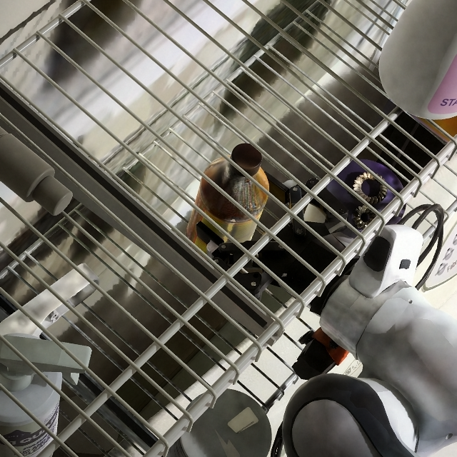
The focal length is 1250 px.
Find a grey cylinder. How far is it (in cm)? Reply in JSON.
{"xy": [18, 176], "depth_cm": 89.8}
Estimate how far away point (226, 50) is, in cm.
101.9
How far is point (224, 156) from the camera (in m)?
0.973
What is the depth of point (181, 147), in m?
1.639
